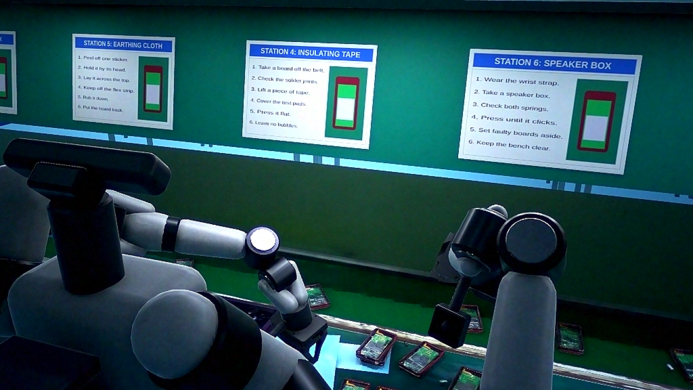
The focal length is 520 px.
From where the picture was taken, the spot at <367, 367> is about 115.7 cm away.
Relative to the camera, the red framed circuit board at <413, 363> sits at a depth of 115.6 cm.
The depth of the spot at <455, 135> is 102.7 cm.
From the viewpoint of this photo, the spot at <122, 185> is 49.5 cm away.
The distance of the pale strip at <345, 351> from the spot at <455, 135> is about 55.8 cm.
